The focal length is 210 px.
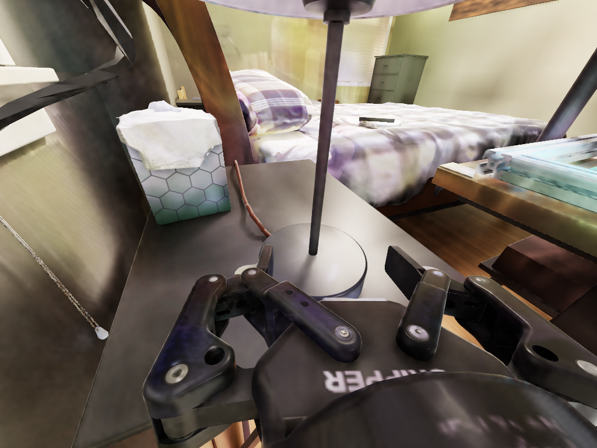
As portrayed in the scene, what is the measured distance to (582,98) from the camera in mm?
441

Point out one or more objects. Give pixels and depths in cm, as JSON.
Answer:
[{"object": "blind pull cord", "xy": [62, 289], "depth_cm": 26.6}, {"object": "lamp cord", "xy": [265, 231], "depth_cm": 29.3}, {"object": "white tissue", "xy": [146, 134], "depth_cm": 24.0}]

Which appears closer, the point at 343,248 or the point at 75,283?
the point at 343,248

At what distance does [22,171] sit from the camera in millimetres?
266

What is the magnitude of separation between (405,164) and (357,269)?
894 mm

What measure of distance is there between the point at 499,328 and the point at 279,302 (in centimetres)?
9.7

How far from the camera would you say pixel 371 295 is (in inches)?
8.83

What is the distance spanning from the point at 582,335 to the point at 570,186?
248 millimetres

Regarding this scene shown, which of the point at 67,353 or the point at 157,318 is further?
the point at 67,353

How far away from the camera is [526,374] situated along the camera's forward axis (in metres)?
0.070

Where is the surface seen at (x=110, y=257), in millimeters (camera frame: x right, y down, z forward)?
(-377, 67, 423)

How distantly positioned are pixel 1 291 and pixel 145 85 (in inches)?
47.34

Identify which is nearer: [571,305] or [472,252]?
[571,305]

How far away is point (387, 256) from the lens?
159 mm

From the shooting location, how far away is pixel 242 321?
0.196 metres

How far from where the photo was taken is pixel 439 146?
0.961 m

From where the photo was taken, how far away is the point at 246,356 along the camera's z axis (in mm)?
171

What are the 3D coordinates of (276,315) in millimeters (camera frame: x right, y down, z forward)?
(-10, 40, 91)
